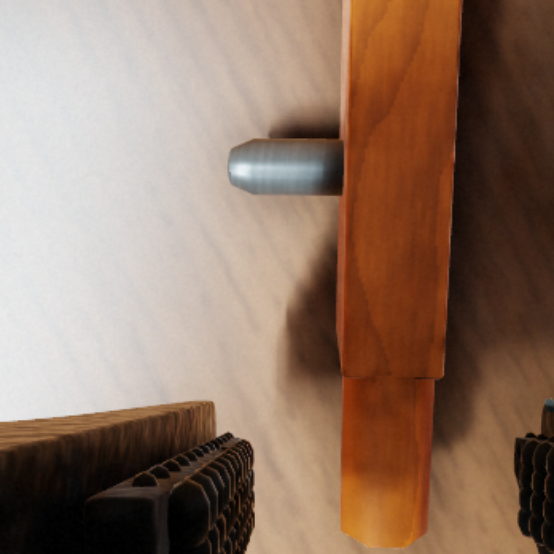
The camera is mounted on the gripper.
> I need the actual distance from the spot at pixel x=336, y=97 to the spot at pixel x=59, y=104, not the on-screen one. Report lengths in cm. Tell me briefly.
About 3.8 cm.
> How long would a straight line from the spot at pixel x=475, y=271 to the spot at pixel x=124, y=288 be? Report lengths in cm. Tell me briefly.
5.0 cm
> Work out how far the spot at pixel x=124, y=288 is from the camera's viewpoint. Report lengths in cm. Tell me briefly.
Close to 10.3 cm.
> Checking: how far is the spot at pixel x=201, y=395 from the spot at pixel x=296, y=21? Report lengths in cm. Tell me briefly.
About 5.5 cm apart.
